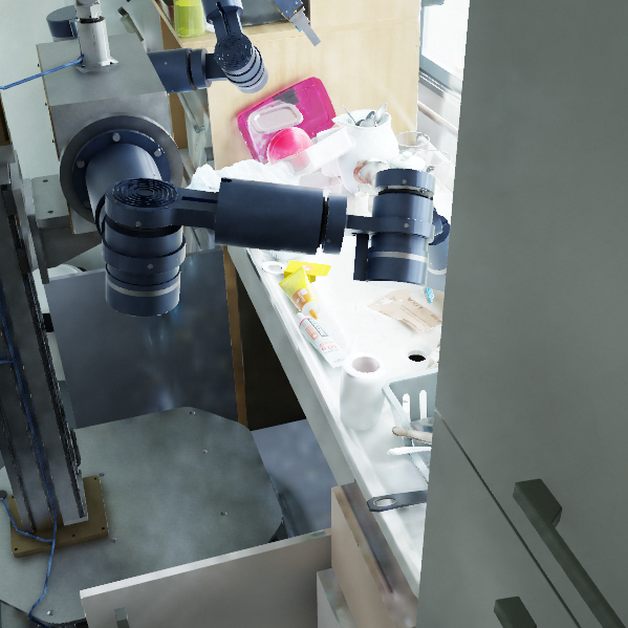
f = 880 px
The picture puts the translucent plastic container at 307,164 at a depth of 6.1 ft.
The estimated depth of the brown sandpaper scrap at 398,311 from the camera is 6.0 ft.
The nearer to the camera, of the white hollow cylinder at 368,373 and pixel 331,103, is the white hollow cylinder at 368,373.
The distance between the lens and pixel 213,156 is 7.0 ft.
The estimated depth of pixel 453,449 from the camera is 2.9 ft.
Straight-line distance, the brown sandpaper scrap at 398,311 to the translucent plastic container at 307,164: 1.2 ft.
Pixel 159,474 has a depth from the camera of 6.3 ft.
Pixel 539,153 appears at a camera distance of 2.1 ft.
